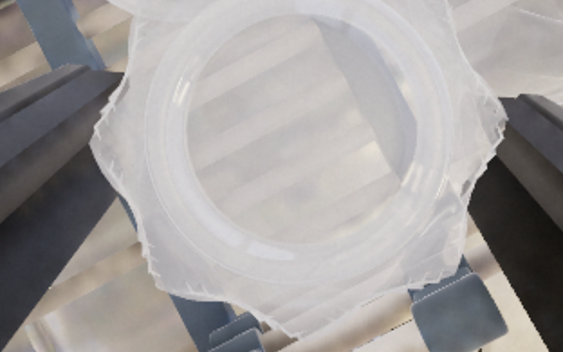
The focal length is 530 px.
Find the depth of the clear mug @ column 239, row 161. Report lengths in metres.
0.078
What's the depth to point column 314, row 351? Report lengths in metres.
0.122
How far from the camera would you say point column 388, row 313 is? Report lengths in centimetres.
12.0
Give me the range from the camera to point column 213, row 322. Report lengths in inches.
6.7
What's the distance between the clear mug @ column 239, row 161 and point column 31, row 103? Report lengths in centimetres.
3.3
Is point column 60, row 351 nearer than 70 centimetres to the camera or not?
Yes
